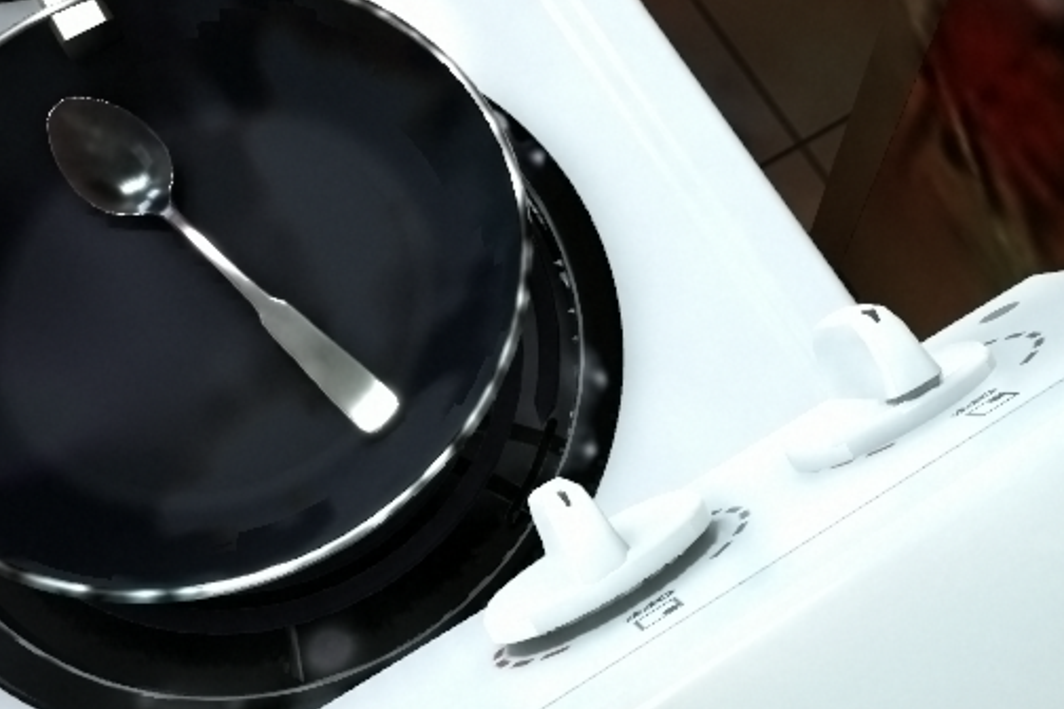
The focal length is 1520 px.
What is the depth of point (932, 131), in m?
1.05
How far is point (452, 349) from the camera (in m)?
0.48
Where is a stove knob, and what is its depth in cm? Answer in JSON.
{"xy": [866, 368], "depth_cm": 30.1}
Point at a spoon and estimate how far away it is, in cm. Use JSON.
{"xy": [91, 140], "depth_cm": 50.6}
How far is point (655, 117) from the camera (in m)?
0.53
